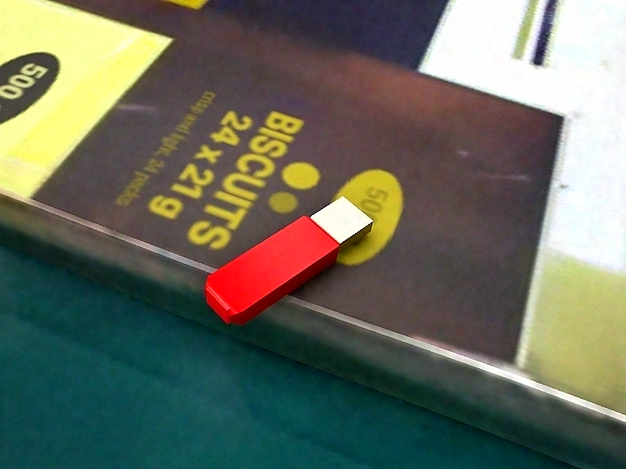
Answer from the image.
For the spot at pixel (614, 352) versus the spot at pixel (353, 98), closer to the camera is the spot at pixel (614, 352).
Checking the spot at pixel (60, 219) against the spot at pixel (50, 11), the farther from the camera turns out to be the spot at pixel (50, 11).
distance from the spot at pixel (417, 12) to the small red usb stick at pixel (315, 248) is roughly 0.134 m
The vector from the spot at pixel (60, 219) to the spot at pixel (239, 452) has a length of 0.079 m.
